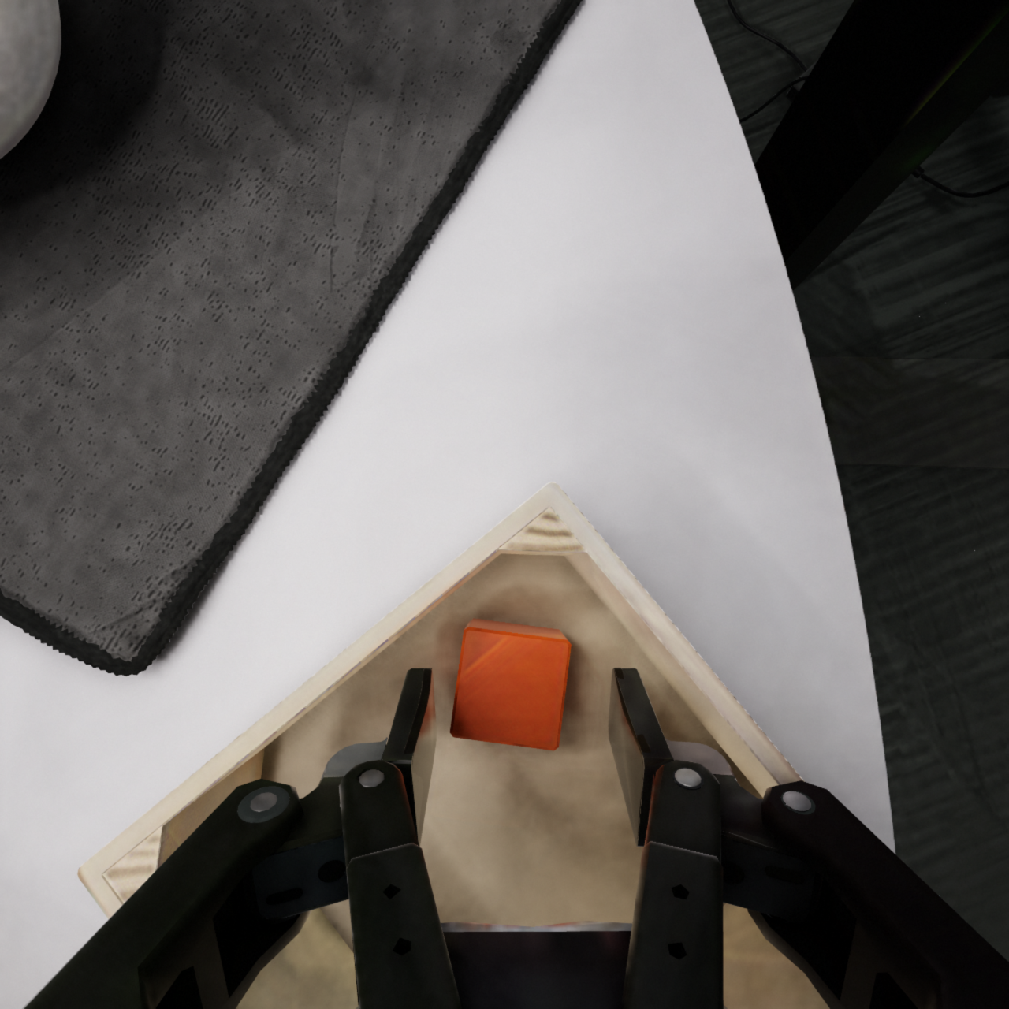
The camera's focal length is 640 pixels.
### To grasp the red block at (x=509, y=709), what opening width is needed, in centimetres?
2.8 centimetres, roughly.

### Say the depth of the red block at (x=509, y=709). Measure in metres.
The red block at (x=509, y=709) sits about 0.166 metres away.

